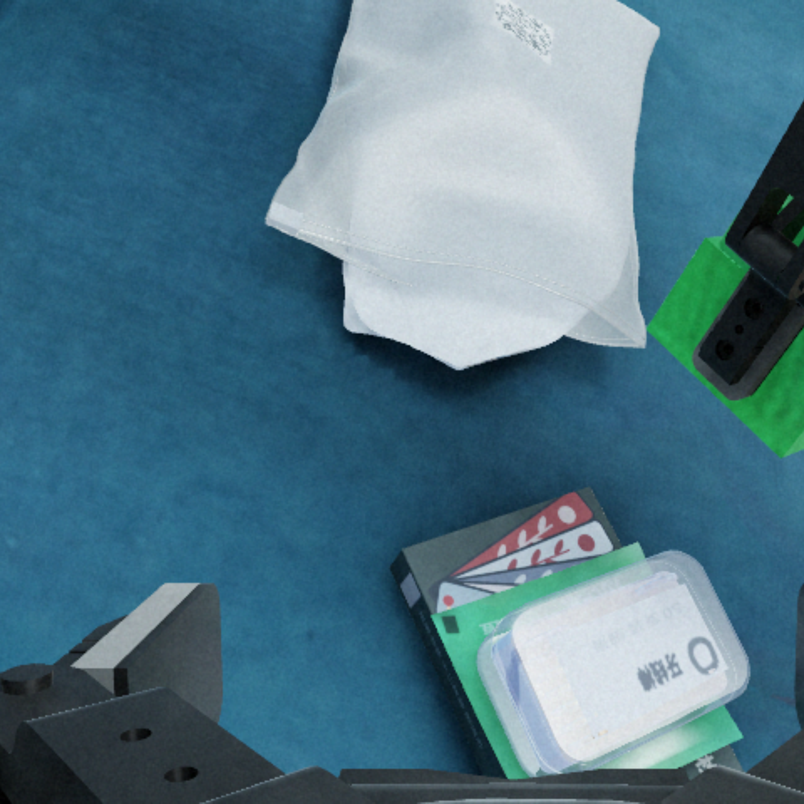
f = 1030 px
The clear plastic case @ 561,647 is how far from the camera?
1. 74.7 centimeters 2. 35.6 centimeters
2
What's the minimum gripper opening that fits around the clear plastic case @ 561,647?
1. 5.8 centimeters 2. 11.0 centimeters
1
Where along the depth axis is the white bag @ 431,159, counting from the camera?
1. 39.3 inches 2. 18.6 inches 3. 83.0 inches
2
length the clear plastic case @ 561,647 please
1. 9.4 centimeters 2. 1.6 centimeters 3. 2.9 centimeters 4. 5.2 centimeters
1
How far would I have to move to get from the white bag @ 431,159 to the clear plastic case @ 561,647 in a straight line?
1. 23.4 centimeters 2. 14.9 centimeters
1
